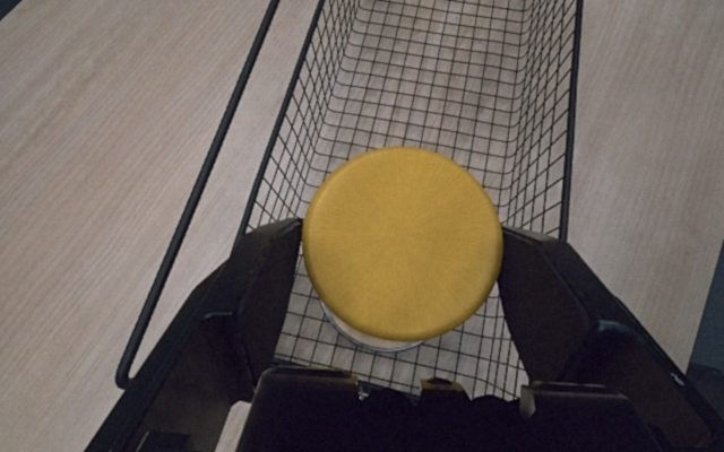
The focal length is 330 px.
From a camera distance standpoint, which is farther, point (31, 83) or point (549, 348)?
point (31, 83)

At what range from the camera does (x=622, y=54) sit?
0.27 meters

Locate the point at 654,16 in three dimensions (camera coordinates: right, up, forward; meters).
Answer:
(0.246, 0.177, 0.279)

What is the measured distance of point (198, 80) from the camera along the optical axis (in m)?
0.27

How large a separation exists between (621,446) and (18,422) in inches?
12.27

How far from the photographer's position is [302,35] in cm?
28.4

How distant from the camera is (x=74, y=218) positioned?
0.24 m

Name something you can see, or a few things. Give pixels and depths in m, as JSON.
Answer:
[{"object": "metal cup", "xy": [381, 269], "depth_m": 0.093}, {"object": "black wire basket", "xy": [307, 43], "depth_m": 0.189}]

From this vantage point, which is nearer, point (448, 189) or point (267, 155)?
point (448, 189)

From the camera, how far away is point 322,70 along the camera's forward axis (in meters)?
0.27

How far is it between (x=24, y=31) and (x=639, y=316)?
536 mm

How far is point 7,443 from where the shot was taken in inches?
7.96

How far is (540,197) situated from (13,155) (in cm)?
40.1

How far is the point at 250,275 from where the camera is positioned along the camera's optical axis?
0.07 meters

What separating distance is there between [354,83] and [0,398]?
1.055ft

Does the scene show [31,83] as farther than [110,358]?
Yes

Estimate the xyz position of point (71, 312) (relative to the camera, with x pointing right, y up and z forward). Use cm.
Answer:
(-19.5, -5.8, 22.3)

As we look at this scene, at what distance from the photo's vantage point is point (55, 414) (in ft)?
0.68
